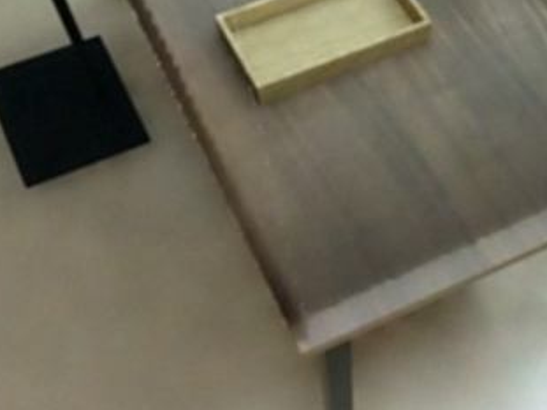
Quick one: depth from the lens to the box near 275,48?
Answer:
4.2 ft
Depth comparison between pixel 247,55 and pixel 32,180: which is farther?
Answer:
pixel 32,180
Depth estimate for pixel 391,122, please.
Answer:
3.9 ft
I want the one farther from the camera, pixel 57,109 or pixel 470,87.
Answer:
pixel 57,109
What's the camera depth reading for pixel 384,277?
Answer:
3.5 ft
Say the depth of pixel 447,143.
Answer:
3.8 ft
